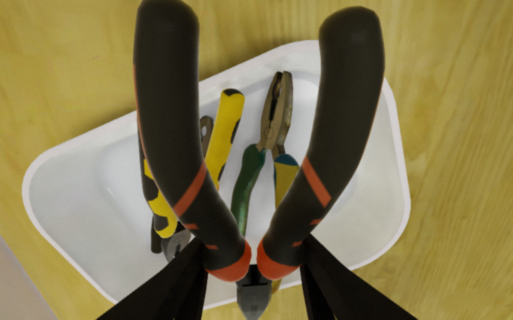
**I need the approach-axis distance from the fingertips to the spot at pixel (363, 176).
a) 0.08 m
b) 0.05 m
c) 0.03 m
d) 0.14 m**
a)

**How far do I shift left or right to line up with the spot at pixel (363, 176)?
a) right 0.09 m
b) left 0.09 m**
a)

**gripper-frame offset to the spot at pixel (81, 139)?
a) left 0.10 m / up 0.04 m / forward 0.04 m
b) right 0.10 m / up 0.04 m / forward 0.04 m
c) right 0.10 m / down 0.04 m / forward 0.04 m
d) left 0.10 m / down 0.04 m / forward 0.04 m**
a)

